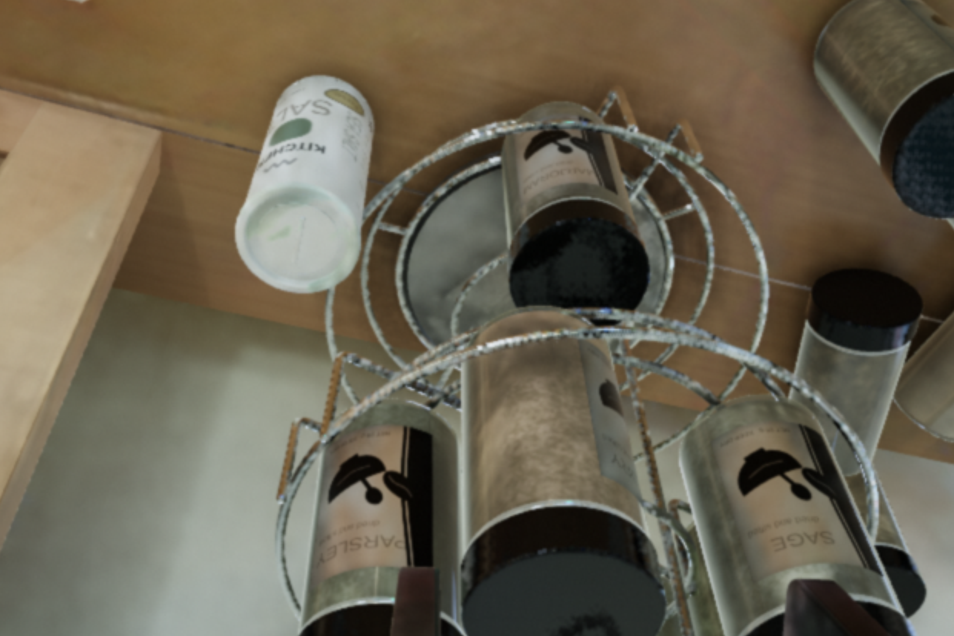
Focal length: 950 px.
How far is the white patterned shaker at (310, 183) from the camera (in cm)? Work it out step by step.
Real span ~ 3.8 cm
Endpoints: (253, 177), (365, 190)
Apparent span = sqrt((365 - 253)**2 + (190 - 177)**2) = 113 px
Depth = focal length * real span / apparent span = 950 * 3.8 / 113 = 31.9 cm
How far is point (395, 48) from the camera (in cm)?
35.8
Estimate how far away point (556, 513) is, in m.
0.199
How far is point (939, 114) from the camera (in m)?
0.280
